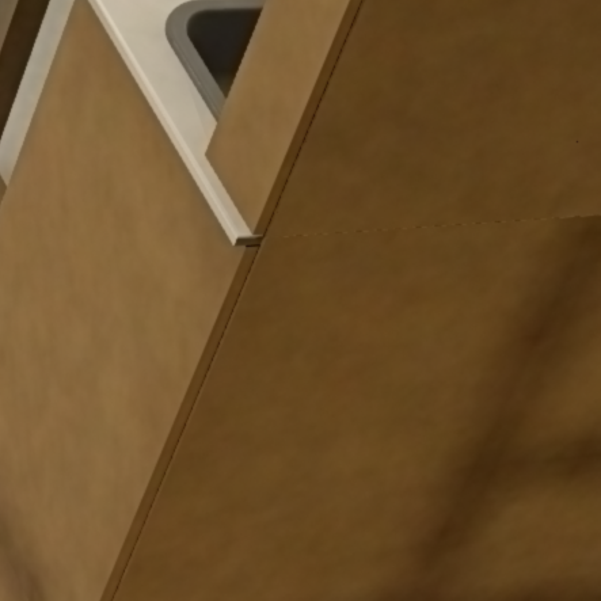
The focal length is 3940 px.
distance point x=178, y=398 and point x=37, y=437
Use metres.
Approximately 0.22 m
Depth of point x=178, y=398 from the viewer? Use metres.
Approximately 2.66 m
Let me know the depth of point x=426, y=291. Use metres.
Approximately 2.68 m
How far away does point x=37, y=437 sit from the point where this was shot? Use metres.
Approximately 2.85 m
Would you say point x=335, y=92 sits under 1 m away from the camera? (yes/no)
No
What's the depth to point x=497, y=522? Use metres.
Approximately 2.92 m
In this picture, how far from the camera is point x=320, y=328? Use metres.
Approximately 2.66 m
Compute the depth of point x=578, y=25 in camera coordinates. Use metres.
Approximately 2.55 m
